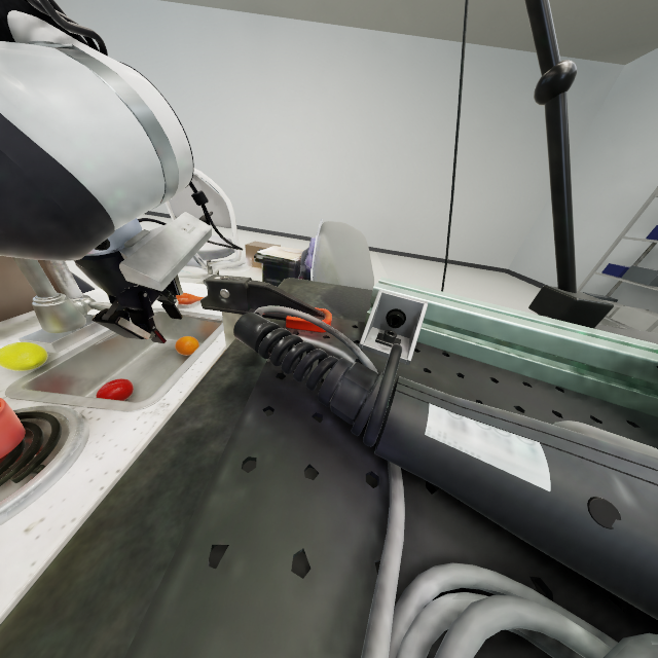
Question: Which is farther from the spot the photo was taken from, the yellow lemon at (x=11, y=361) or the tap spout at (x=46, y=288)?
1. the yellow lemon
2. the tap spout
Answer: 2. the tap spout

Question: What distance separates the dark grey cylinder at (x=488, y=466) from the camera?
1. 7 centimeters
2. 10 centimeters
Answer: 1. 7 centimeters

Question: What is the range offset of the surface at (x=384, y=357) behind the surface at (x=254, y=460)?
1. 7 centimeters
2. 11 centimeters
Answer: 1. 7 centimeters

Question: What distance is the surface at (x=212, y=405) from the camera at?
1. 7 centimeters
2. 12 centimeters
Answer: 2. 12 centimeters

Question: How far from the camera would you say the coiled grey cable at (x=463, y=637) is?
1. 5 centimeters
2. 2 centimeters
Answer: 1. 5 centimeters

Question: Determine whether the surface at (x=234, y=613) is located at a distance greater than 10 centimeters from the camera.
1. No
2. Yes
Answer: 1. No

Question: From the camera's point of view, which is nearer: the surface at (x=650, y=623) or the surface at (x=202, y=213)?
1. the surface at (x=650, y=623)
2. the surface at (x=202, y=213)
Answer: 1. the surface at (x=650, y=623)

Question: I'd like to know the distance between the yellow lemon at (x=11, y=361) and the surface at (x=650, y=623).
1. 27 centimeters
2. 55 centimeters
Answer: 2. 55 centimeters

